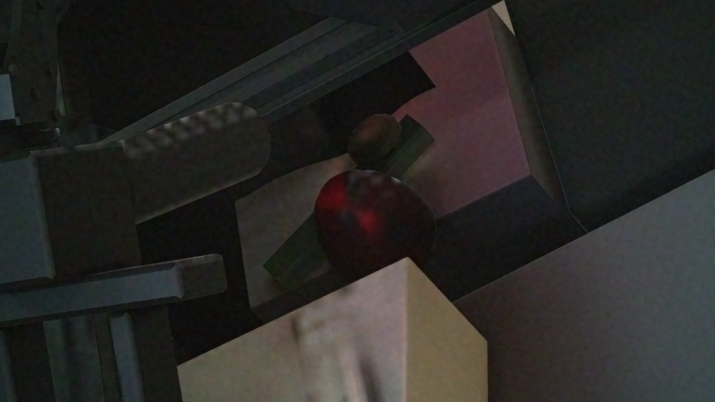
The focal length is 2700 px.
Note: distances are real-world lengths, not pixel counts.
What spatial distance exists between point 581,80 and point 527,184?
6.2cm

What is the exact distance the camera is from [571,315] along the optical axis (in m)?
1.32

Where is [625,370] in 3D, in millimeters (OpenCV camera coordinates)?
(127, 81, 1283)

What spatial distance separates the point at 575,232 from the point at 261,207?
17.4 cm

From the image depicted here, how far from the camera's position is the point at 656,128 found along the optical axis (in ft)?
4.45

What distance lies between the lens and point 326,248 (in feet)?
4.51

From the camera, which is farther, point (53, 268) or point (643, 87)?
point (643, 87)

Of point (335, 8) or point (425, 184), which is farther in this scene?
point (425, 184)

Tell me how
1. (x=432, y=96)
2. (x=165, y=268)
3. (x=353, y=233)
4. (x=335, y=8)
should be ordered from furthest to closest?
1. (x=432, y=96)
2. (x=353, y=233)
3. (x=335, y=8)
4. (x=165, y=268)

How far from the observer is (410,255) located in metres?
1.37

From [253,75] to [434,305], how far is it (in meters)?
0.22

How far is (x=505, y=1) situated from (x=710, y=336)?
0.903 feet

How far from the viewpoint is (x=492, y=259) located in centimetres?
142.9

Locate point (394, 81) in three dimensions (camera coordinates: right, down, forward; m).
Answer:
(0.020, -0.064, 1.443)

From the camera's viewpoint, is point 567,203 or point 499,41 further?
point 499,41

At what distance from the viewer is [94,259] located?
2.719ft

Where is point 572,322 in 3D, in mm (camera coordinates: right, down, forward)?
(105, 59, 1315)

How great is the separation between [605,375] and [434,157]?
7.45 inches

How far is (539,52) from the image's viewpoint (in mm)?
1426

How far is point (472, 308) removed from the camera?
135.3 cm

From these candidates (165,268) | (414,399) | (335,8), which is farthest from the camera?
(414,399)

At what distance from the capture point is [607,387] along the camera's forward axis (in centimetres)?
128.3

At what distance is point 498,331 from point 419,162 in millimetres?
130
